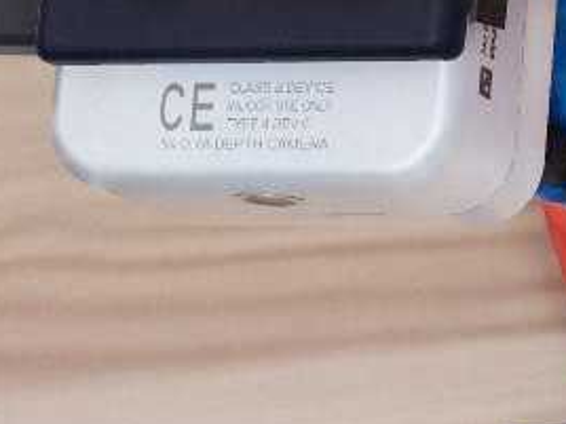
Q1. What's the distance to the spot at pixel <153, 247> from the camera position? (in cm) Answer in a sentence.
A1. The depth is 58.6 cm.

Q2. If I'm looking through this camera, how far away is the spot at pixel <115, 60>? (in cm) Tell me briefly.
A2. About 32.0 cm.

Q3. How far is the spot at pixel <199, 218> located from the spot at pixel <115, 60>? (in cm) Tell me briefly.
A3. roughly 2.3 cm

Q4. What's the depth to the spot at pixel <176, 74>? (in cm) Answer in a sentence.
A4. It's roughly 31.9 cm from the lens.

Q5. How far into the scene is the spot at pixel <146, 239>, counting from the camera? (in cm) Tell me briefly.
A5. 58.7 cm or so.

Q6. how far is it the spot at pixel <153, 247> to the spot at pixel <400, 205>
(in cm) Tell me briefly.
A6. Approximately 27.0 cm.

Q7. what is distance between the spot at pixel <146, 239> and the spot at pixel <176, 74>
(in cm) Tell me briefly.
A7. 26.9 cm or so.

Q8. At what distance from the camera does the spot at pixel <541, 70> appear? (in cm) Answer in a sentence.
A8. Its depth is about 32.5 cm.

